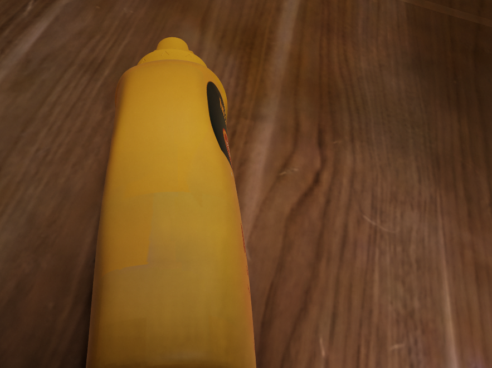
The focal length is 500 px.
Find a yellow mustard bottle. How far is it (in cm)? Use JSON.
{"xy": [140, 334], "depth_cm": 12.7}
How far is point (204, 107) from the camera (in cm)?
19.2
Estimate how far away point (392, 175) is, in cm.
30.7
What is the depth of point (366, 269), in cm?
26.0
